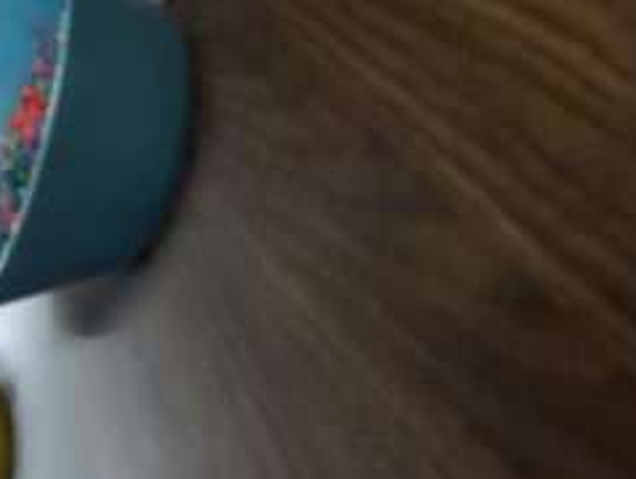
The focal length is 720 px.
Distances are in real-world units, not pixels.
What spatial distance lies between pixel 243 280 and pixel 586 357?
0.125 m

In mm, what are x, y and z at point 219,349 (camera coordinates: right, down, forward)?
(-35, 38, 244)

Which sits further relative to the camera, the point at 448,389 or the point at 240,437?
the point at 240,437

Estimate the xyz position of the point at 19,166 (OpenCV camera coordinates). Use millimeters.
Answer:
(-140, -34, 323)

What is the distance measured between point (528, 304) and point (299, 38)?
12.7 cm

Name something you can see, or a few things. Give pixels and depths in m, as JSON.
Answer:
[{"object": "blue bowl", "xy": [126, 158], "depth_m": 0.253}]

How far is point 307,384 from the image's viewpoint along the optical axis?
20.5cm

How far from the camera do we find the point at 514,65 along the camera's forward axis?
16.8 centimetres

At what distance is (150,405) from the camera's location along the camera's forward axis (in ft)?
0.909

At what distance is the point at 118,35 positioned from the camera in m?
0.245

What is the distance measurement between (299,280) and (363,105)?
5.5 cm

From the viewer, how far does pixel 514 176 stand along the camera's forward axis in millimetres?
163

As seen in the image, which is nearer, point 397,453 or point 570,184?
point 570,184

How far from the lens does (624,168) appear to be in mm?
144

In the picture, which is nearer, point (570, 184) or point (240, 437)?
point (570, 184)

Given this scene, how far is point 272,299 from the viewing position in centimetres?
22.5

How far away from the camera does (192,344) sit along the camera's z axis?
259mm

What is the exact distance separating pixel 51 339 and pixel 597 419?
314mm
